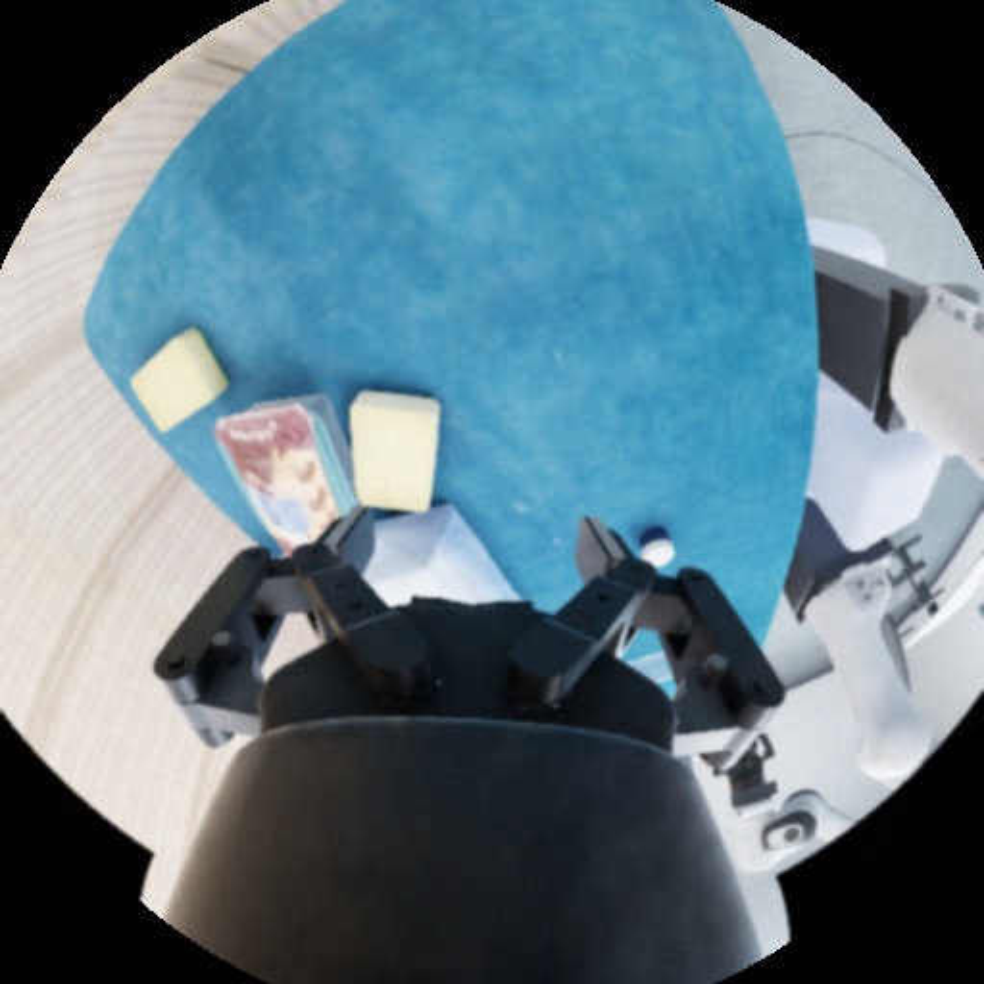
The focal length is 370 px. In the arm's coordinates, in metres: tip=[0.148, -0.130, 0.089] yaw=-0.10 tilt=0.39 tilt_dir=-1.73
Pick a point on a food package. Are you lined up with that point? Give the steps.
Food package: pixel (258, 435)
Spot straight below the gripper: (489, 369)
Error right in the picture ≈ -0.171 m
Error up in the picture ≈ -0.022 m
Picture right, in the arm's axes = (cos(yaw), sin(yaw)) = (cos(-0.10), sin(-0.10)) = (0.995, -0.100)
Picture up, in the arm's axes = (-sin(yaw), cos(yaw)) = (0.100, 0.995)
Move = error right × picture right + error up × picture up = -0.171 × (0.995, -0.100) + (-0.022) × (0.100, 0.995) = (-0.172, -0.005) m
Goal = tip + move = (0.148, -0.130) + (-0.172, -0.005) = (-0.024, -0.135) m
Length of the move = √((-0.172)² + (-0.005)²) = 0.172 m
Lined up (within 0.02 m)? 0.172 ≥ 0.02, so no
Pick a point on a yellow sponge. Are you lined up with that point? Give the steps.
Yellow sponge: pixel (402, 446)
Spot straight below the gripper: (489, 369)
Error right in the picture ≈ -0.067 m
Error up in the picture ≈ -0.058 m
Picture right, in the arm's axes = (cos(yaw), sin(yaw)) = (cos(-0.10), sin(-0.10)) = (0.995, -0.100)
Picture up, in the arm's axes = (-sin(yaw), cos(yaw)) = (0.100, 0.995)
Move = error right × picture right + error up × picture up = -0.067 × (0.995, -0.100) + (-0.058) × (0.100, 0.995) = (-0.072, -0.051) m
Goal = tip + move = (0.148, -0.130) + (-0.072, -0.051) = (0.076, -0.181) m
Length of the move = √((-0.072)² + (-0.051)²) = 0.088 m
Lined up (within 0.02 m)? 0.088 ≥ 0.02, so no
